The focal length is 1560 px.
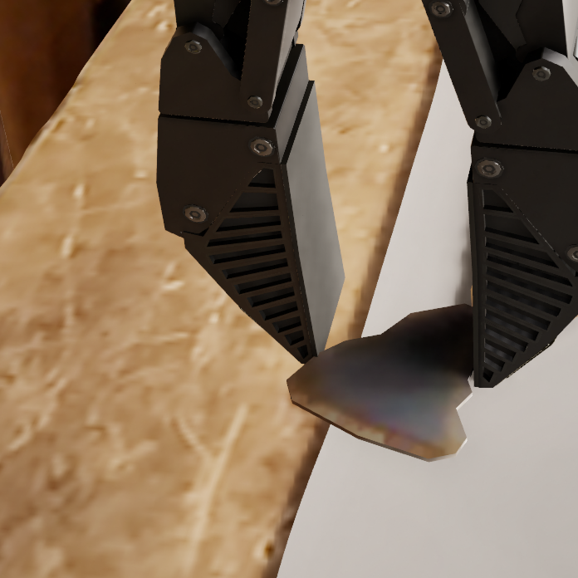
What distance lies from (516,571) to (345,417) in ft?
0.184

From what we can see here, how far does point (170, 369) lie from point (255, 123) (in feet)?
0.433

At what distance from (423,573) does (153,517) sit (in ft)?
0.225

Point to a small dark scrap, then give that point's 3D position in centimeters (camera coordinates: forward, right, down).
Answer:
[384, 394], at (34.4, 2.1, 2.3)

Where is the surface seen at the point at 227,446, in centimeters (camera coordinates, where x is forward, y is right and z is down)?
(39.6, -1.5, 4.0)

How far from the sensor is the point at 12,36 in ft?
3.894

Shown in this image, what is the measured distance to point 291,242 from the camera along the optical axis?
32.6 cm

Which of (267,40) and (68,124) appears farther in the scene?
(68,124)

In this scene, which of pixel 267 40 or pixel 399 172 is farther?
pixel 399 172

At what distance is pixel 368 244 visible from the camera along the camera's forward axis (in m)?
0.455

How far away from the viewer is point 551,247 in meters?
0.308

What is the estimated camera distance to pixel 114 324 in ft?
1.432

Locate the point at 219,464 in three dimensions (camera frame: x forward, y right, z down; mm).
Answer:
(392, -17, 44)

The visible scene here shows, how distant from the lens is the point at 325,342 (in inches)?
14.13

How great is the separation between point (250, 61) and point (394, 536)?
0.130 m

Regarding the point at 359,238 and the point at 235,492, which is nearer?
the point at 235,492

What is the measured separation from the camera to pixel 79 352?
0.429m

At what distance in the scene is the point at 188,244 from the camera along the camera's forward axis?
0.334 m
